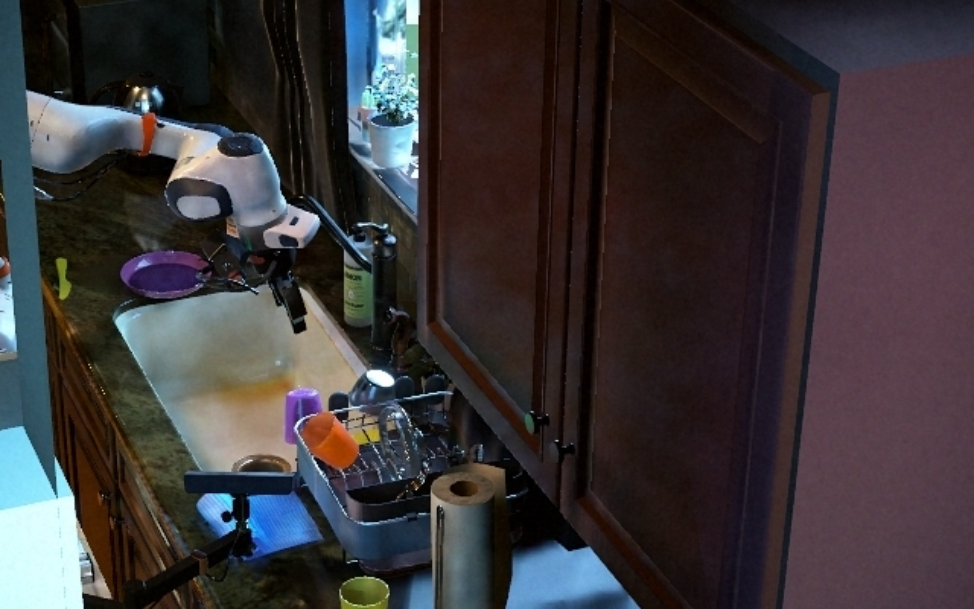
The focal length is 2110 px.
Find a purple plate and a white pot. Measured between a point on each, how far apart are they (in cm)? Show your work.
Purple plate: pixel (180, 270), depth: about 433.7 cm
White pot: pixel (401, 131), depth: about 411.2 cm
Gap across the image: about 53.5 cm
Depth gap = 433.7 - 411.2 = 22.5 cm
Total distance = sqrt(gap across the image^2 + depth gap^2) = sqrt(53.5^2 + 22.5^2) = 58.0 cm
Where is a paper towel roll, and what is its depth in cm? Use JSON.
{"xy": [486, 500], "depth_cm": 311.0}
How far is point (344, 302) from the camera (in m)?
4.14
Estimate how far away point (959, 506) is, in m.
2.23
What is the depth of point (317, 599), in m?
3.36
